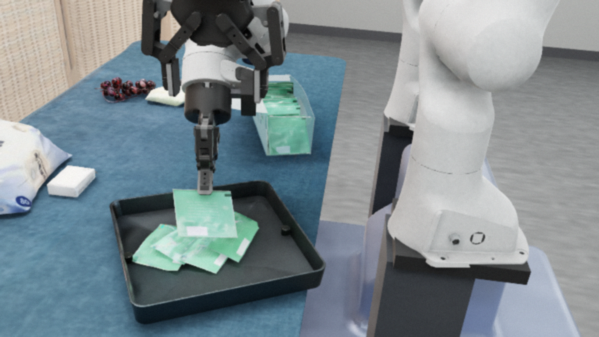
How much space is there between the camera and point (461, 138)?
2.573 feet

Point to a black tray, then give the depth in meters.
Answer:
(267,274), 0.828 meters

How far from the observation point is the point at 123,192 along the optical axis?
1009 millimetres

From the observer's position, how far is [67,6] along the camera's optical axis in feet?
6.487

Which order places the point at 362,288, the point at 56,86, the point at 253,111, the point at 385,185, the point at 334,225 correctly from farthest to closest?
the point at 56,86, the point at 334,225, the point at 385,185, the point at 362,288, the point at 253,111

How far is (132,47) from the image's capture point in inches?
69.26

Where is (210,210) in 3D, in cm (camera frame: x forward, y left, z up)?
(85.1, 13.6, -6.4)

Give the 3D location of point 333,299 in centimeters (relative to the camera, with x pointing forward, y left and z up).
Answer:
(128.5, -7.8, -30.2)

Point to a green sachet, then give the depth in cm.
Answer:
(217, 216), 85.0 cm

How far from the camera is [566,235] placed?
2.294 meters

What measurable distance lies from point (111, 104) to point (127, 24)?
1009 mm

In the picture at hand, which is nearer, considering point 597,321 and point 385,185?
point 385,185

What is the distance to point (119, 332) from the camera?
71.4 centimetres

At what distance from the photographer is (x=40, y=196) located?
982mm

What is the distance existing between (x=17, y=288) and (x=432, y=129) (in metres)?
0.622

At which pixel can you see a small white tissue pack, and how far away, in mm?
(79, 179), 997 mm

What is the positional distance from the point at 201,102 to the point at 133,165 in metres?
0.307

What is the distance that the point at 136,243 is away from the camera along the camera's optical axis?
86.9 centimetres

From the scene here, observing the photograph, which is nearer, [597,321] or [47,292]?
[47,292]

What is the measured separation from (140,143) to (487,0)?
77.2 cm
